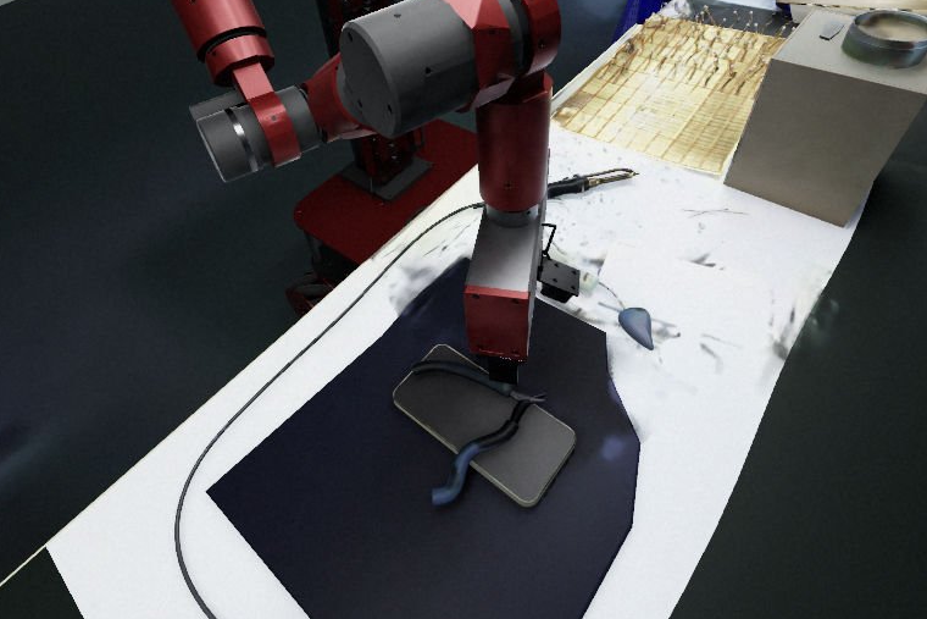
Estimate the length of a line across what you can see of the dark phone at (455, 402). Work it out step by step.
Actual size ≈ 8.9 cm
Edges: (420, 374), (492, 432)
Size in pixels = √((492 - 420)² + (432 - 374)²) = 92 px
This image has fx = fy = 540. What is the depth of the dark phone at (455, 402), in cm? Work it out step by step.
Depth = focal length · actual size / size in pixels = 540 · 8.9 / 92 = 52.2 cm
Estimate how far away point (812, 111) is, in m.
0.568
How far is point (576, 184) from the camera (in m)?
0.694
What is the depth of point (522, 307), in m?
0.345
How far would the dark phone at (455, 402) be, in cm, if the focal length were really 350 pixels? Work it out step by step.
Depth = focal length · actual size / size in pixels = 350 · 8.9 / 92 = 33.9 cm
